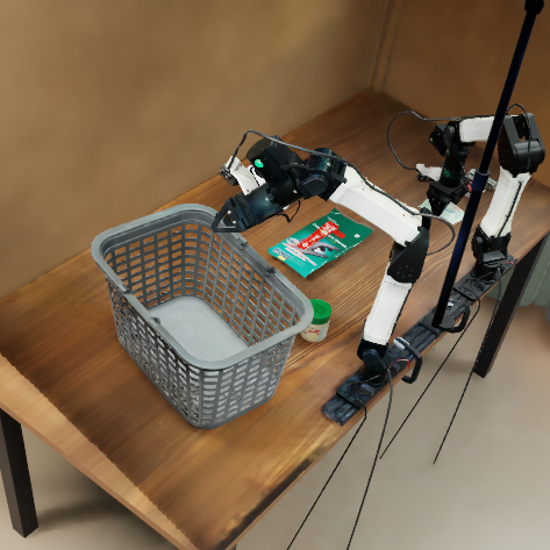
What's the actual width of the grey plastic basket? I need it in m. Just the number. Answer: 0.48
